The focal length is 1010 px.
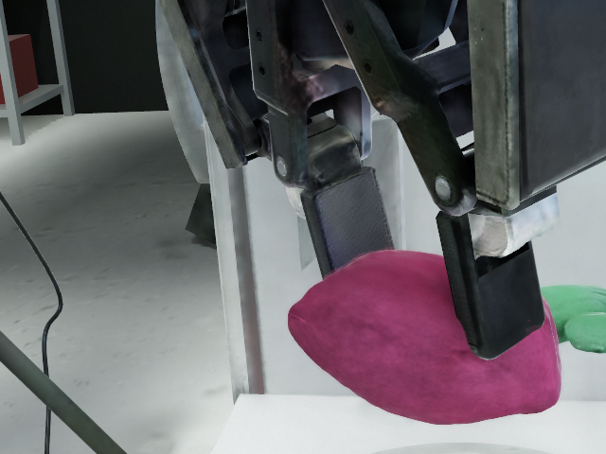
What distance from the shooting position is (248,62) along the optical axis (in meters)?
0.284

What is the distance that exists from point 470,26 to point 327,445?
0.928 feet

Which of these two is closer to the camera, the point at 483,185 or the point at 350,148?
the point at 483,185

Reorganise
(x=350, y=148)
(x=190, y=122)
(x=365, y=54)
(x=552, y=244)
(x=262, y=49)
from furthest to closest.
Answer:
(x=190, y=122)
(x=552, y=244)
(x=350, y=148)
(x=262, y=49)
(x=365, y=54)

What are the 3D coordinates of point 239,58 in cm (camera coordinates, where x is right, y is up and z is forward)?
(-1.8, 4.7, 28.2)

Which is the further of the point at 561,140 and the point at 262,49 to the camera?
the point at 262,49

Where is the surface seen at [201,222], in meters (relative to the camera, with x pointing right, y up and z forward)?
(-0.207, 0.009, 2.055)

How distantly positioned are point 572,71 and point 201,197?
1875 millimetres

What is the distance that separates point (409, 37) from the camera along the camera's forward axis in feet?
0.715

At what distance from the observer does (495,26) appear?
18.1 cm

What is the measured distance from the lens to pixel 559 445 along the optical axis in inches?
16.61

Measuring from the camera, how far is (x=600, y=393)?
0.453 meters

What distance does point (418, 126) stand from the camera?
0.215m

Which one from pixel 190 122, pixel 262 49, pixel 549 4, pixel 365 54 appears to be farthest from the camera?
pixel 190 122

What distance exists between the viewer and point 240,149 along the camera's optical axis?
0.280 meters

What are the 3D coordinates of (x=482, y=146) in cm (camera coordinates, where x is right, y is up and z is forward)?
(3.4, 1.6, 19.5)

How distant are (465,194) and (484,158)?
19 mm

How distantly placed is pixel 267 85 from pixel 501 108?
0.080 meters

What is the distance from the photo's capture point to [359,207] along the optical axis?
27.7cm

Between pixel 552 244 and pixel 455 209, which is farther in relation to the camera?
pixel 552 244

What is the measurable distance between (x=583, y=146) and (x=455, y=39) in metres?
0.050

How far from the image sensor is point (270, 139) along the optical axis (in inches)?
10.60

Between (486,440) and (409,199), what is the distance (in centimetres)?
10.8
